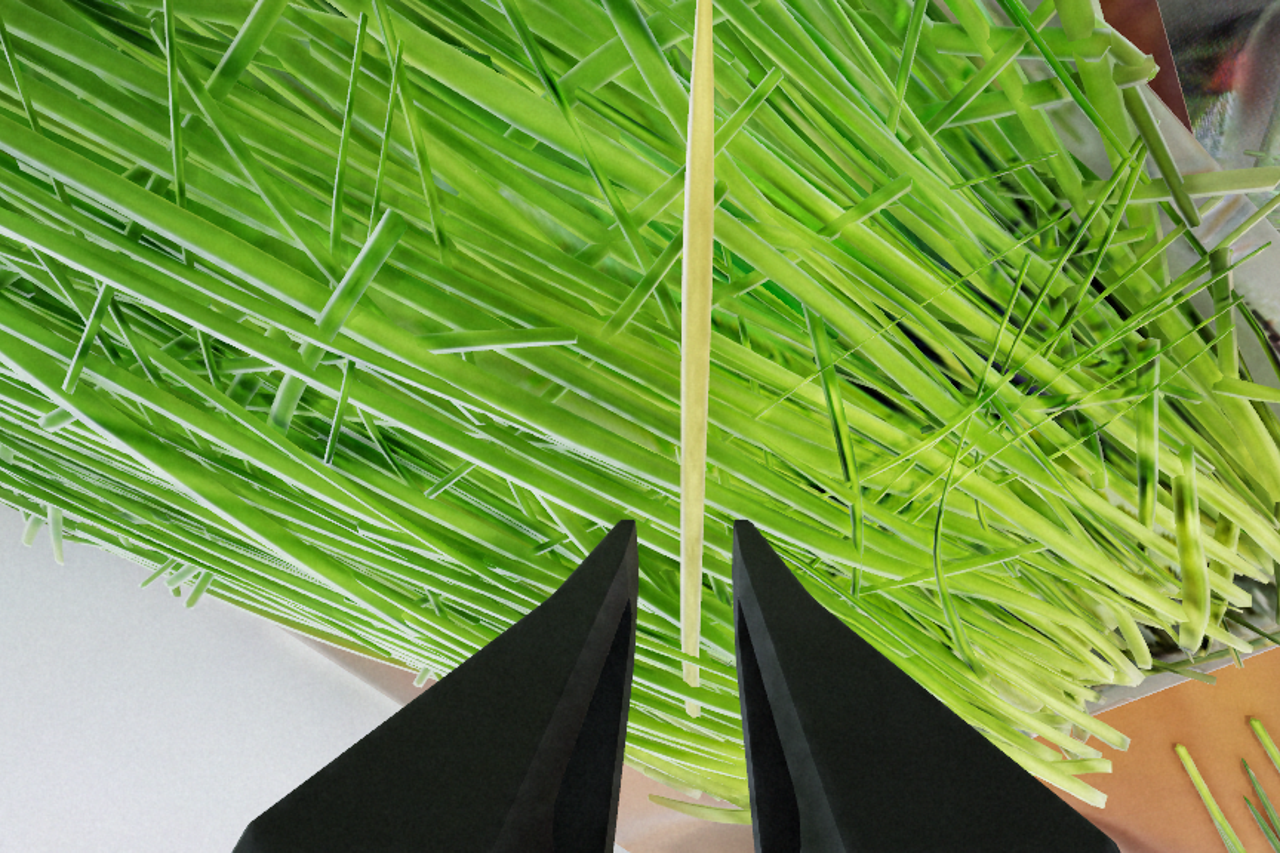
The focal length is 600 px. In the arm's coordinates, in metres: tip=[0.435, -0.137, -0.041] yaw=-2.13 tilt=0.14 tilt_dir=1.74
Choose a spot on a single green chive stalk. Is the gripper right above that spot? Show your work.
Single green chive stalk: at (1230, 844)
Spot straight below the gripper: (687, 529)
Offset right in the picture ≈ 0.282 m
Offset up in the picture ≈ -0.296 m
Picture right, in the arm's axes = (cos(yaw), sin(yaw)) = (cos(-2.13), sin(-2.13)) = (-0.531, -0.848)
Picture up, in the arm's axes = (-sin(yaw), cos(yaw)) = (0.848, -0.531)
Move = offset right * picture right + offset up * picture up = 0.282 * (-0.531, -0.848) + (-0.296) * (0.848, -0.531) = (-0.401, -0.082) m
New position = tip + move = (0.435, -0.137) + (-0.401, -0.082) = (0.034, -0.219) m
Distance to move = sqrt((-0.401)^2 + (-0.082)^2) = 0.409 m
Lined up (within 0.02 m)? 0.409 >= 0.02, so no
